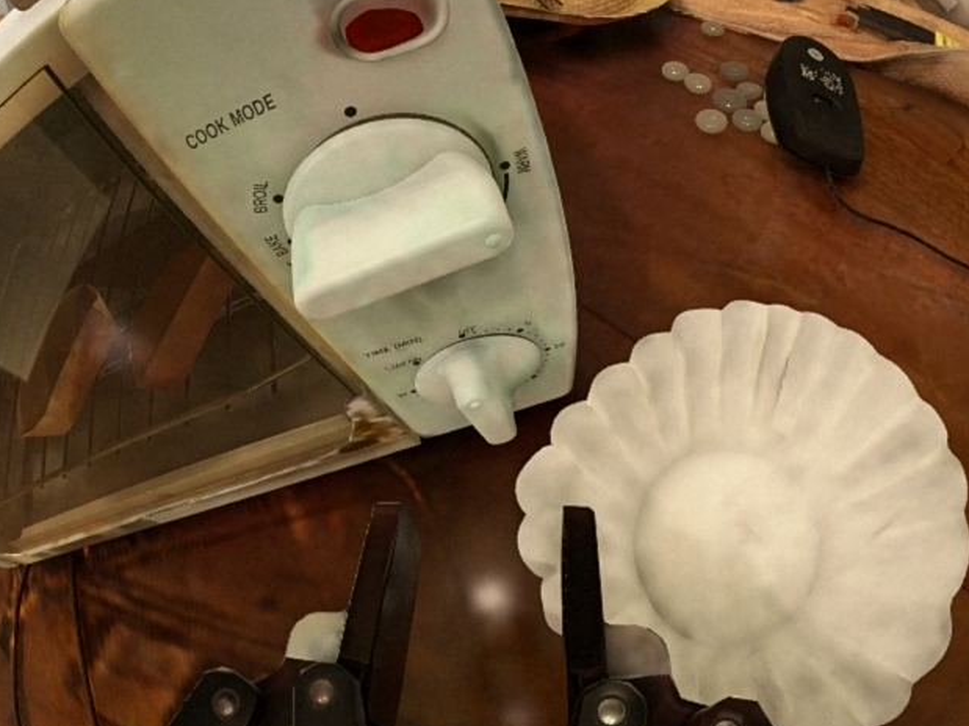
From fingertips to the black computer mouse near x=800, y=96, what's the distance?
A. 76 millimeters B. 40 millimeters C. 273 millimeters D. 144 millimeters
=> C
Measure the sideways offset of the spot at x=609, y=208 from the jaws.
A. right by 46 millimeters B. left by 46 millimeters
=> A
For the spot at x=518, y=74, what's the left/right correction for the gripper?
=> Right by 9 millimeters.
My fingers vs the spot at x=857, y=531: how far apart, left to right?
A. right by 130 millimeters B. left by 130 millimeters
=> A
